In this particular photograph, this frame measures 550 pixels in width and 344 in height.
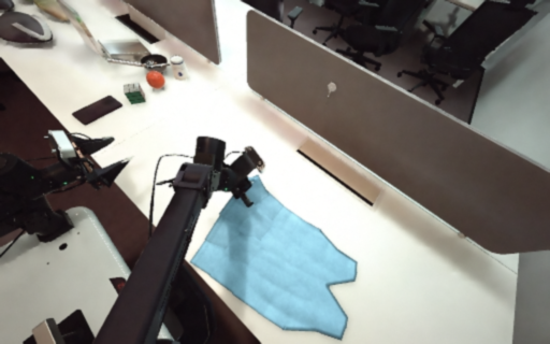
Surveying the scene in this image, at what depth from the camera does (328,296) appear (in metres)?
0.560

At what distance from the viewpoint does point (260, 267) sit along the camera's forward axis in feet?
1.886

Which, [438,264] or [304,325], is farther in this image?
[438,264]

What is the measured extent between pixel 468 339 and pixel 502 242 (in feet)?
1.049

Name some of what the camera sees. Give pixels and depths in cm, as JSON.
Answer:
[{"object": "black phone", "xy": [96, 114], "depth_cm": 77.2}, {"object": "thin upright slab", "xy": [77, 20], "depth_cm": 82.0}, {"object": "bowl", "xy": [153, 63], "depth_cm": 89.9}, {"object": "paper cup", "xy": [183, 72], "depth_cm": 92.3}, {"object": "sleeveless shirt", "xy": [288, 258], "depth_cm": 59.7}, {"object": "puzzle cube", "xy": [138, 97], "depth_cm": 81.6}]

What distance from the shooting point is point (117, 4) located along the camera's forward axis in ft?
4.012

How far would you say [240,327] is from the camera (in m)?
1.091

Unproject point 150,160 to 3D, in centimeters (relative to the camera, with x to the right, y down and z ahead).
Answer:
(-46.5, -4.2, 71.1)

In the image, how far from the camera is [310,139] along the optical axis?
85.9cm

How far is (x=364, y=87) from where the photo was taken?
0.590 meters

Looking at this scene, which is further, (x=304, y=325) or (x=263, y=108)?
(x=263, y=108)

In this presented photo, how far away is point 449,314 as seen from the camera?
1.902 feet

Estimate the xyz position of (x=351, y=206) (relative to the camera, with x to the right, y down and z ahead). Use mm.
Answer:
(291, 132, 718)

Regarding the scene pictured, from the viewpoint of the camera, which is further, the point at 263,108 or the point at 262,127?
the point at 263,108

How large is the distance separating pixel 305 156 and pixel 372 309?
0.555 meters

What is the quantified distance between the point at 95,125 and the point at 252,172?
0.661 meters

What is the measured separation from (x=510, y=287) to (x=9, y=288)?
58.54 inches

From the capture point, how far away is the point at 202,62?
40.77 inches
